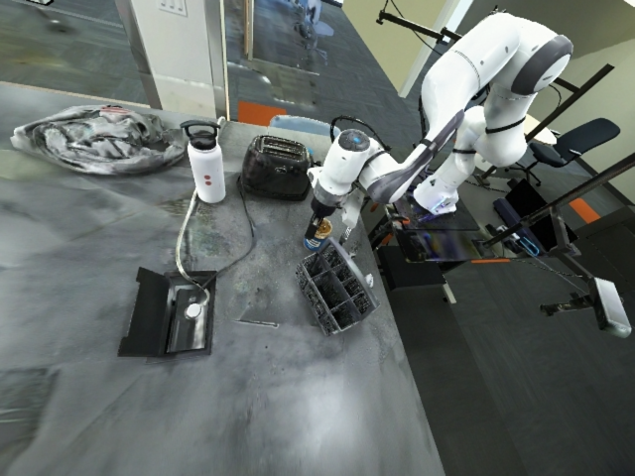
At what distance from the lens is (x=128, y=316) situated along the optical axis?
55.2 cm

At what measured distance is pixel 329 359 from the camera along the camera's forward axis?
62.4 centimetres

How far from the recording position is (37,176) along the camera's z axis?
67.9 cm

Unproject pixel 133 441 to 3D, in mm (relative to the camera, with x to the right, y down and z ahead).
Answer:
(-368, 408, 445)

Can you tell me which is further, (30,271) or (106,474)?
(30,271)

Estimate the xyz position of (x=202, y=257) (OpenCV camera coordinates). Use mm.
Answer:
(-351, 59, 682)

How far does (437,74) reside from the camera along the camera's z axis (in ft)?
1.52

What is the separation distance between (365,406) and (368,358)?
0.11 metres

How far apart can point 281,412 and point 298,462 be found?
100 millimetres

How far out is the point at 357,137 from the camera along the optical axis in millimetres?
476

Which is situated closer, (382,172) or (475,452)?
(382,172)

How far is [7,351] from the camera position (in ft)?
1.53

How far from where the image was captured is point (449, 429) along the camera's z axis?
58.27 inches

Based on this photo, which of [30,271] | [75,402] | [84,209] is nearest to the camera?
[75,402]

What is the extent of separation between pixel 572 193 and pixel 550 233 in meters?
0.38

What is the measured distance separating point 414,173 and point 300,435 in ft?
2.17

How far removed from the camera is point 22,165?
2.248 feet
